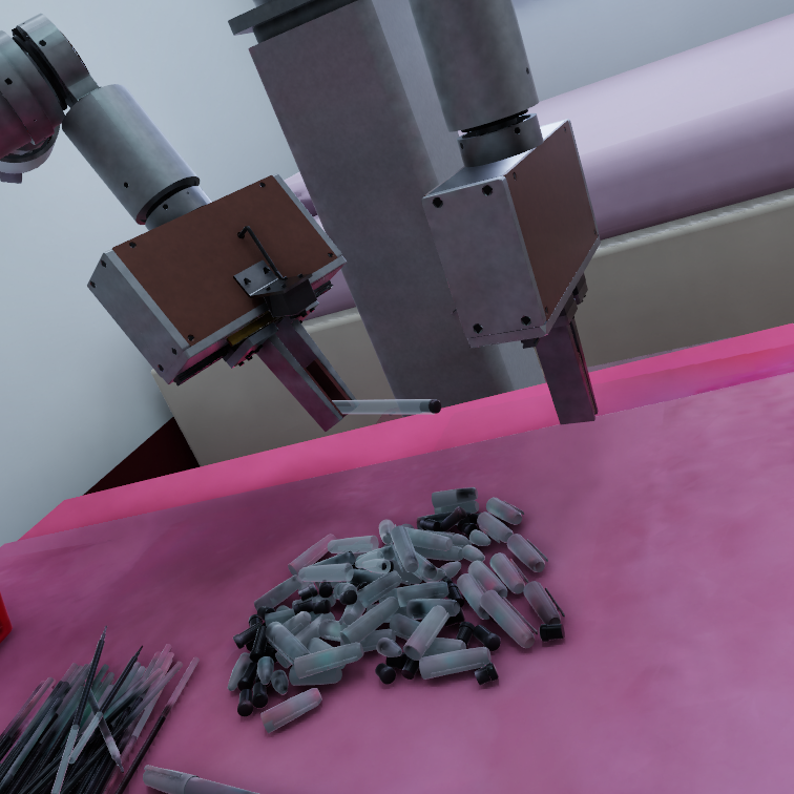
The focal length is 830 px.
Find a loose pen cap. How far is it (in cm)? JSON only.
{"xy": [427, 625], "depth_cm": 43.3}
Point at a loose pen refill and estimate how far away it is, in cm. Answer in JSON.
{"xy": [41, 691], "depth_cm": 53.0}
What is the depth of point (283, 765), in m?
0.407
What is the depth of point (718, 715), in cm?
34.2
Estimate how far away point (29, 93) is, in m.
0.528
